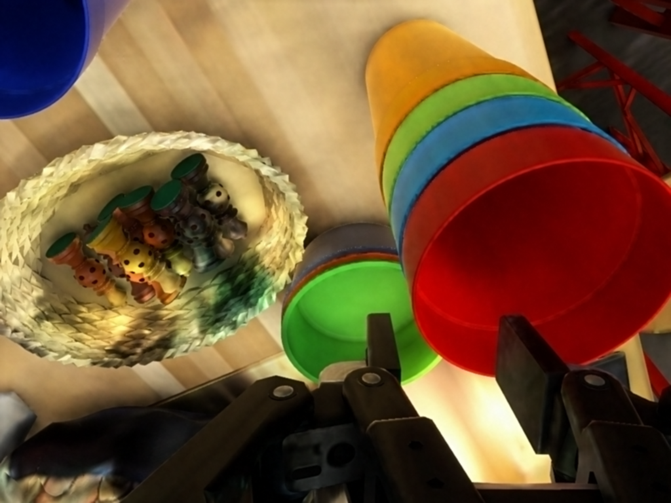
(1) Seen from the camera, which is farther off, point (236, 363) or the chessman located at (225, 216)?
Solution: point (236, 363)
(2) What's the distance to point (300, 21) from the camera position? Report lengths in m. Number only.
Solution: 0.344
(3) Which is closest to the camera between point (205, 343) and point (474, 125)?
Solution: point (474, 125)
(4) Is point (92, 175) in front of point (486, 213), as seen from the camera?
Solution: no
